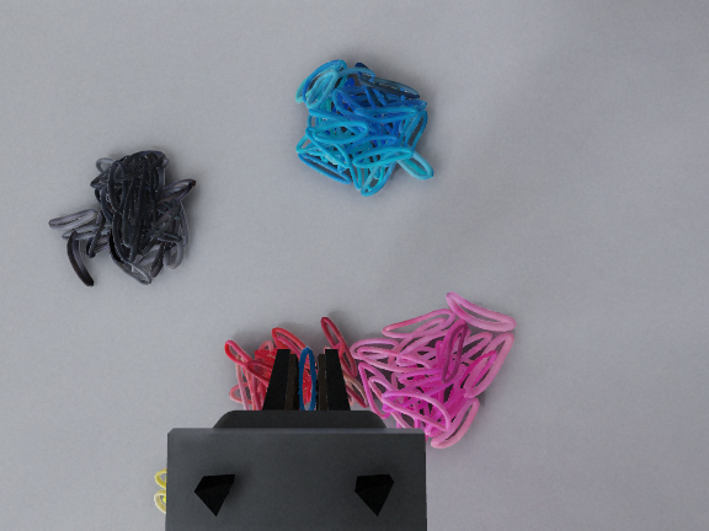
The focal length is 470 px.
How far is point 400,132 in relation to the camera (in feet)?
0.62

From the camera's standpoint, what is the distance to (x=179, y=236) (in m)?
0.19

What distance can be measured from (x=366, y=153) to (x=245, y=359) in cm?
9.6

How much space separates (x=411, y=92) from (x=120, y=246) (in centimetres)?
14.0

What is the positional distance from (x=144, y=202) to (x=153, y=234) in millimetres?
15

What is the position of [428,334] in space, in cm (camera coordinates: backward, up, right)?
(-18.0, -2.6, 2.8)

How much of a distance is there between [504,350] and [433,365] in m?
0.03

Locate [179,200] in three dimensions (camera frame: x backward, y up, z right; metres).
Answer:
(-0.199, 0.029, -0.077)

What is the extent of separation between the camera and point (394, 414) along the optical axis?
0.579ft

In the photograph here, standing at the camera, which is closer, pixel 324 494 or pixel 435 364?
pixel 324 494

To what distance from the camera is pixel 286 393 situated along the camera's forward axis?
12.5 centimetres

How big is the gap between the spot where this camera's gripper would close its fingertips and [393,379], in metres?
0.04

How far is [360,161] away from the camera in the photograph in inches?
7.54

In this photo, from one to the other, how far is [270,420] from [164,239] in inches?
6.20

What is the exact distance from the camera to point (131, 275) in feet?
0.66

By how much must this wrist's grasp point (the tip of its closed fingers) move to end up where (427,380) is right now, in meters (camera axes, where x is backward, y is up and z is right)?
(-0.020, -0.002, 0.042)

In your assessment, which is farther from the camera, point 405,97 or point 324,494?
point 405,97

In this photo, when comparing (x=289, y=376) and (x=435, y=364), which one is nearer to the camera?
(x=289, y=376)

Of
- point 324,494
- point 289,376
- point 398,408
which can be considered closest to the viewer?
point 324,494

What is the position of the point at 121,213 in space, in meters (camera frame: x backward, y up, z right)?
(-0.196, 0.023, -0.102)

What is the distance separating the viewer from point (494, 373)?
177mm

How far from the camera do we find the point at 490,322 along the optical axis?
180mm

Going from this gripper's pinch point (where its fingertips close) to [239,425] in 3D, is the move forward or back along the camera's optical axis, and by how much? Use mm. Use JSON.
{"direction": "back", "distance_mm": 95}

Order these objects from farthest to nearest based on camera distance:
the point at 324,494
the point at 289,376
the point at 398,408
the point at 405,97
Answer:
the point at 405,97 > the point at 398,408 > the point at 289,376 > the point at 324,494

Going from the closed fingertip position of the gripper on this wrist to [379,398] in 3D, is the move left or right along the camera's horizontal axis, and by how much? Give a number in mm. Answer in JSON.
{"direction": "right", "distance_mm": 25}

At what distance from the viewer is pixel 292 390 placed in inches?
5.04
